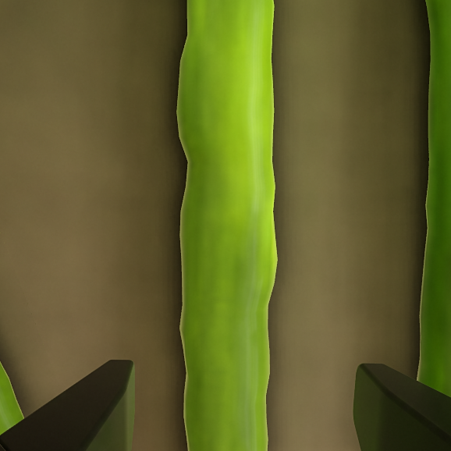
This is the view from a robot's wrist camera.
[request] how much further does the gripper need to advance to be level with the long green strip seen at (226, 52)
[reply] 3.9 centimeters
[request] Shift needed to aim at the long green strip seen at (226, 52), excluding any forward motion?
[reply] 0.1 centimeters to the left and 5.5 centimeters up
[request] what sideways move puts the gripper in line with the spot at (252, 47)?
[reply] 0.4 centimeters to the right
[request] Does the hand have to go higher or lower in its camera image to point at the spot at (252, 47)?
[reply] up
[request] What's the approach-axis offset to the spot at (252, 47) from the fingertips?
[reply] 3.9 centimeters
